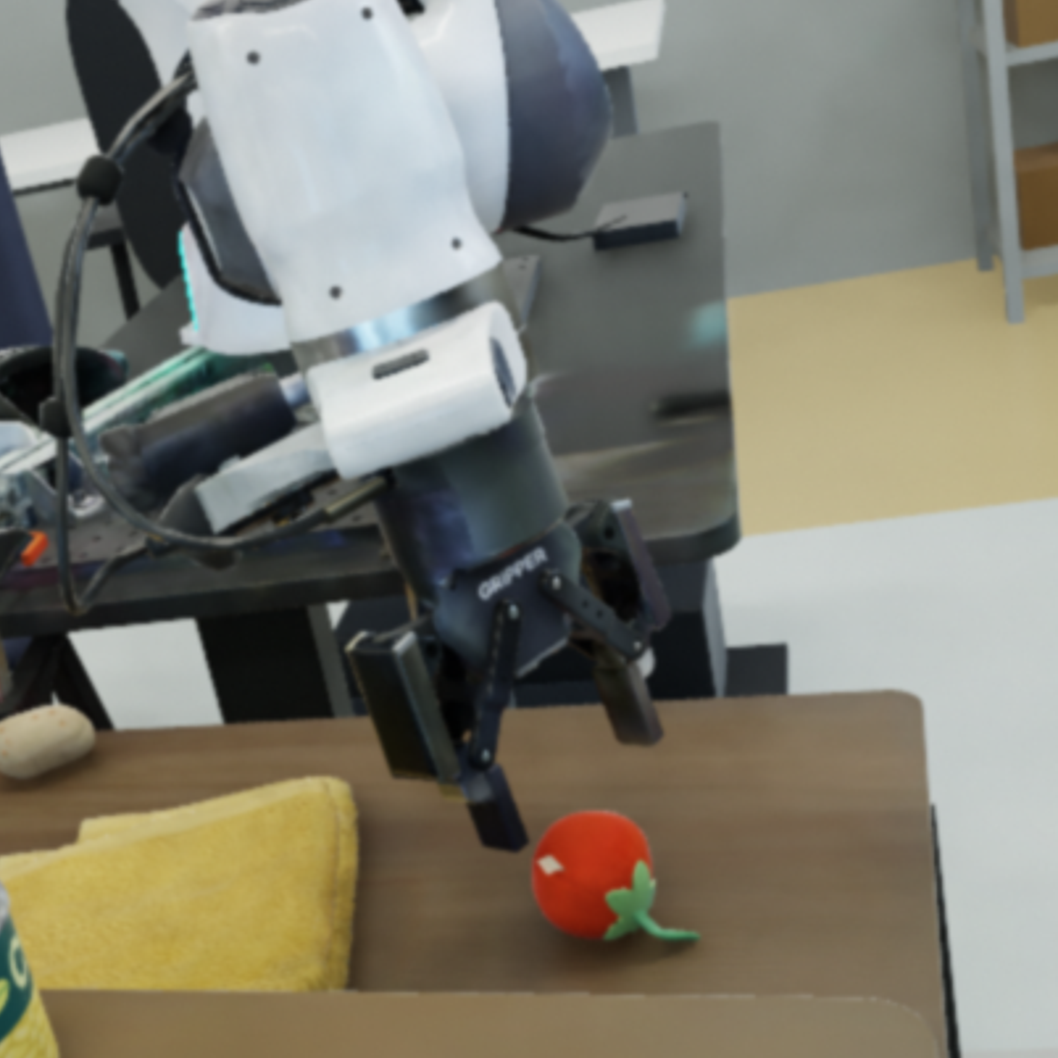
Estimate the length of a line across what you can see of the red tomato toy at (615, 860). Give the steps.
Physical size: about 5.1 cm
Edge pixels: (615, 813), (615, 938)
Apparent size = 938 - 813 = 125 px
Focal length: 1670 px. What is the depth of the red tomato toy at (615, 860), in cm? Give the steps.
Depth = focal length * physical size / apparent size = 1670 * 5.1 / 125 = 68.1 cm
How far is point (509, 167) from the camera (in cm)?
69.1
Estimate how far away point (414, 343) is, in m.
0.608
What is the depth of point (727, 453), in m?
0.987
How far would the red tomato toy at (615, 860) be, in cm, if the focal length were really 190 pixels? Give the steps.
Depth = focal length * physical size / apparent size = 190 * 5.1 / 125 = 7.8 cm
